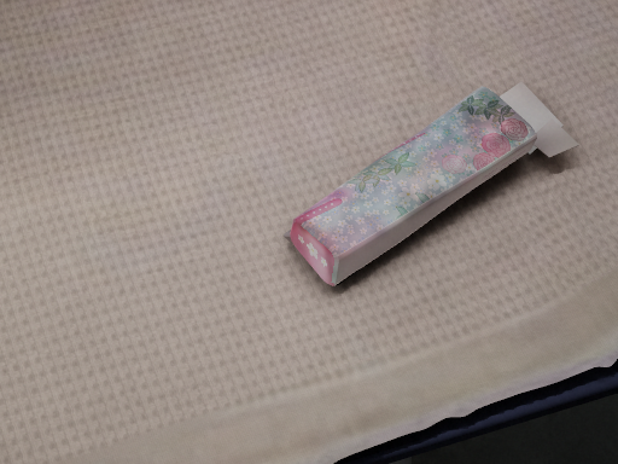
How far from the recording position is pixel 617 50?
1320 mm

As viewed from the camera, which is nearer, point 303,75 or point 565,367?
point 565,367

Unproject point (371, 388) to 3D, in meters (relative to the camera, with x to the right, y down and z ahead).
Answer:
(0.043, 0.108, 1.131)

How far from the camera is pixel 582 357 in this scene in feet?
3.75

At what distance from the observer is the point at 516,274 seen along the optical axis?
118.8 cm

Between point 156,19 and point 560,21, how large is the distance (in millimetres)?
332

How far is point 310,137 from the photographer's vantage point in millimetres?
1271

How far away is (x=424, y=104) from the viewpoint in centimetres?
128.9

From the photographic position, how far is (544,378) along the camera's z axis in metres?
1.13

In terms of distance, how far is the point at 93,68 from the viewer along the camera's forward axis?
131.4 centimetres

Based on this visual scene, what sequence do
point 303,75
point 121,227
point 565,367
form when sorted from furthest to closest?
point 303,75 → point 121,227 → point 565,367

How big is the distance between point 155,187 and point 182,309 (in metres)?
0.12

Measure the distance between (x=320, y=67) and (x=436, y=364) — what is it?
0.29m

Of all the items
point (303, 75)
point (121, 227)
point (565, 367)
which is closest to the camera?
point (565, 367)

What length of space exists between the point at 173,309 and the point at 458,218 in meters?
0.22

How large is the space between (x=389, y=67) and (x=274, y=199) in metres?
0.16

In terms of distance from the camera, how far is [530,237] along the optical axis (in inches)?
47.55

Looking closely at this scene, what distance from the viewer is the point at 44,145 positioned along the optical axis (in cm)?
126.7

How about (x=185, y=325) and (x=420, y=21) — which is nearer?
(x=185, y=325)

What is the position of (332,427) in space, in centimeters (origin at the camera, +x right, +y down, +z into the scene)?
(1.6, 13.3, 111.3)

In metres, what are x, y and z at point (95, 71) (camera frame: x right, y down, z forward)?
(-0.171, -0.128, 1.312)

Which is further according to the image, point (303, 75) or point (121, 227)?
point (303, 75)

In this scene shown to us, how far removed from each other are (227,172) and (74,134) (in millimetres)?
126
